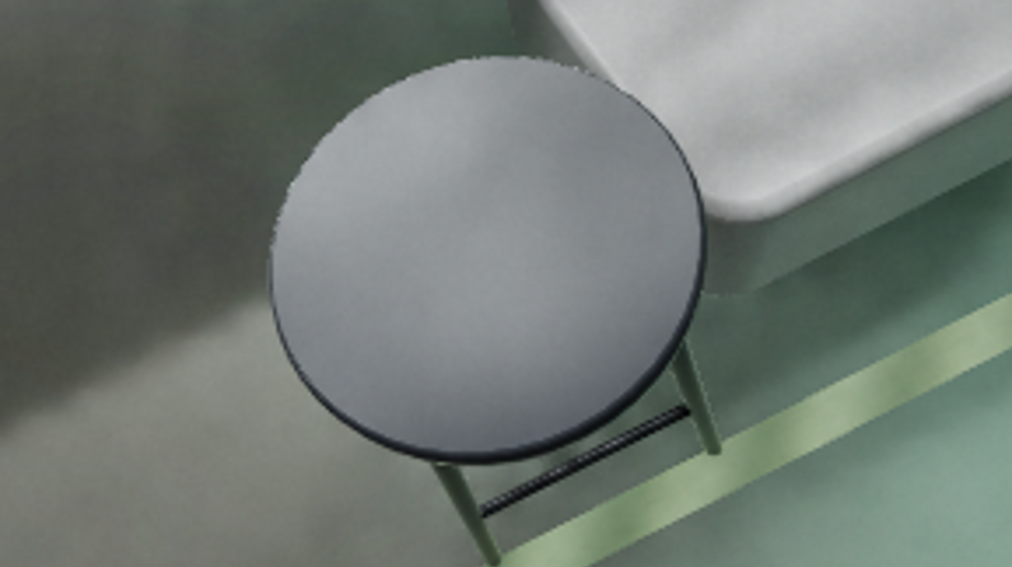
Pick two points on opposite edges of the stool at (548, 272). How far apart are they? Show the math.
Physical size ≈ 27.7 cm
Opposite edges: (312, 393), (700, 196)
Apparent size = √((700 - 312)² + (393 - 196)²) = 435 px
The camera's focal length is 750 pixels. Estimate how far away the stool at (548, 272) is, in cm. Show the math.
Depth = focal length · physical size / apparent size = 750 · 27.7 / 435 = 47.8 cm
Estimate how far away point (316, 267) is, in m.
0.520
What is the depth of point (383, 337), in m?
0.484
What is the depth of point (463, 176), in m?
0.526
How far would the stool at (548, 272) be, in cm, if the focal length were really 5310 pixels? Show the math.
Depth = focal length · physical size / apparent size = 5310 · 27.7 / 435 = 338.1 cm
